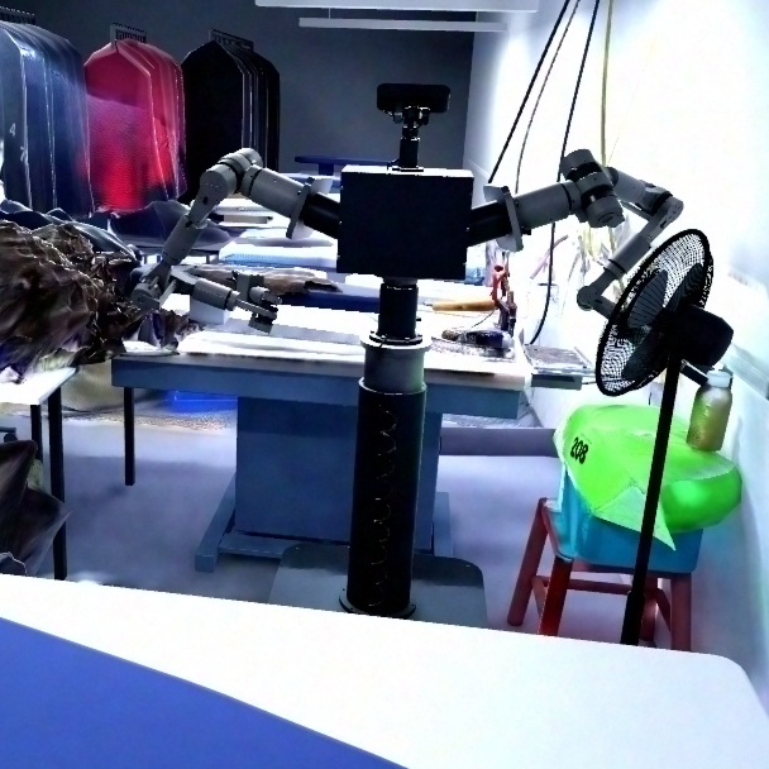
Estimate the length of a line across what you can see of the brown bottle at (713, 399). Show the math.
Physical size ≈ 18.5 cm
Endpoints: (701, 450), (720, 370)
Apparent size = sqrt((720 - 701)^2 + (450 - 370)^2) = 82 px
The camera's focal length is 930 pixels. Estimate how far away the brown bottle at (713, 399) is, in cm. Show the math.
Distance from the camera = focal length * physical size / apparent size = 930 * 18.5 / 82 = 209.8 cm
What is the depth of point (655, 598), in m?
2.508
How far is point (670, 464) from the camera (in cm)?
207.3
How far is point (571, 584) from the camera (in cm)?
255.4
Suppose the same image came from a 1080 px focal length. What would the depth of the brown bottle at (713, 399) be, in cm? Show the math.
Distance from the camera = focal length * physical size / apparent size = 1080 * 18.5 / 82 = 243.7 cm
